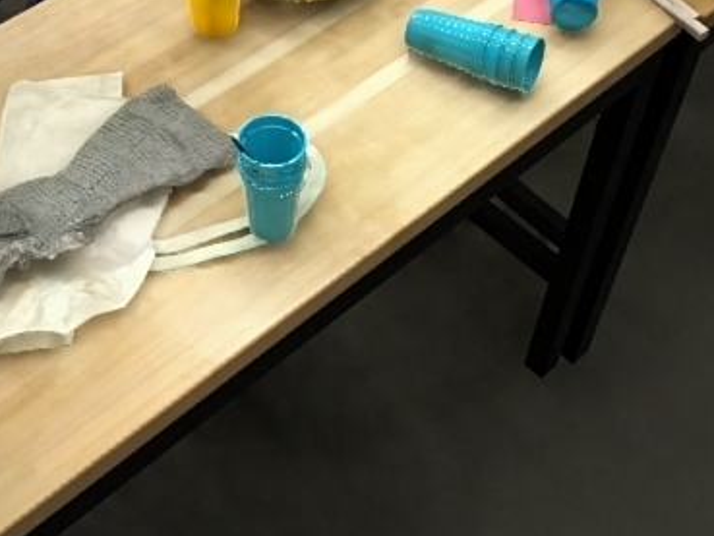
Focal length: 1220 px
Operator: Depth reading at the upright blue cup near (264, 140)?
[a] 6.31 metres
[b] 1.37 metres
[c] 2.93 metres
Robot: [b]
Operator: How far from the camera would you say the gray cloth near (119, 161) is?
[a] 1.46 metres
[b] 3.02 metres
Robot: [a]
Operator: I need the actual distance from the upright blue cup near (264, 140) to the spot at pixel (494, 269), not the on-screen one.
[a] 2.61 metres
[b] 5.14 metres
[c] 10.14 metres
[d] 1.32 metres
Robot: [d]
